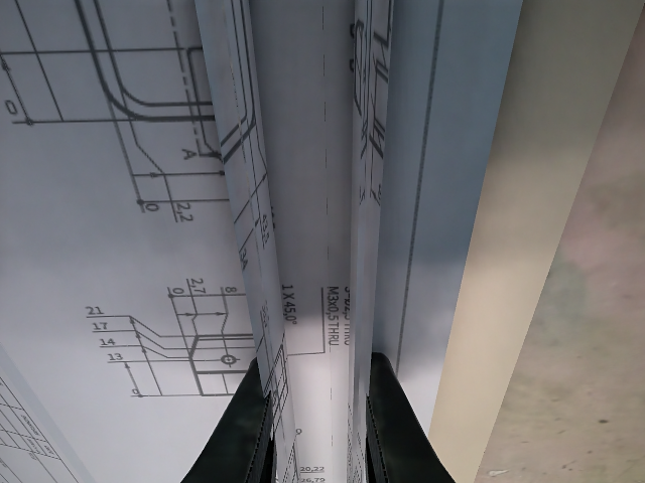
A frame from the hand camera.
Which is at a greater distance from the camera, the spot at pixel (25, 199) or the spot at pixel (100, 353)? Answer: The spot at pixel (100, 353).
I'd like the distance from the camera to the spot at pixel (89, 319). Measure in inches. Answer: 3.6 inches.
Now determine: the spot at pixel (446, 245) or the spot at pixel (116, 435), which is farther from the camera? Answer: The spot at pixel (116, 435).
camera to the spot at pixel (364, 430) distance pls
Measure in inches. Answer: 3.6 inches.
